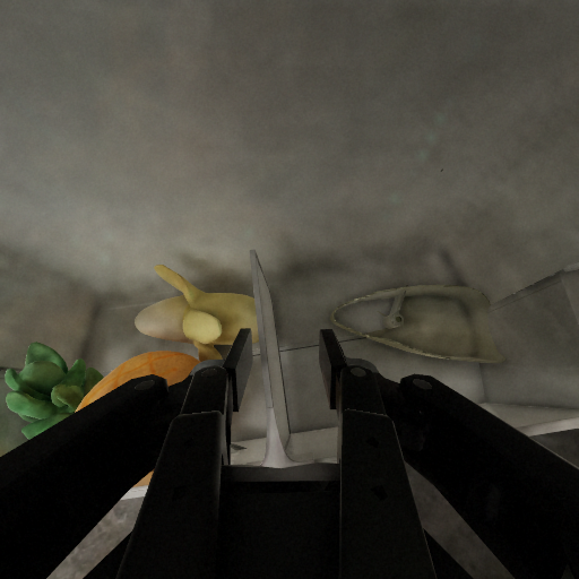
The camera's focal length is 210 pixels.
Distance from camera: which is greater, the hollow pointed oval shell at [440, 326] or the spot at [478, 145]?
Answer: The hollow pointed oval shell at [440, 326]
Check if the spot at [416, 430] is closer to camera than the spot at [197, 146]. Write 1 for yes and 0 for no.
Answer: 1
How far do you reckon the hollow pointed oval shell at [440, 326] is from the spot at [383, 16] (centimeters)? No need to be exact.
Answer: 23 centimetres
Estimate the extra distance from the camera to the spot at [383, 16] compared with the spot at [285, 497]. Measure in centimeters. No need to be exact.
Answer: 5 centimetres
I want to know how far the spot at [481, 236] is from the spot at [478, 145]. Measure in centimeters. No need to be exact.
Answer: 9 centimetres
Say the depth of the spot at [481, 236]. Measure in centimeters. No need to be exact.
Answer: 20 centimetres
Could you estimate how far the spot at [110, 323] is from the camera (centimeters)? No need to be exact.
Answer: 24 centimetres
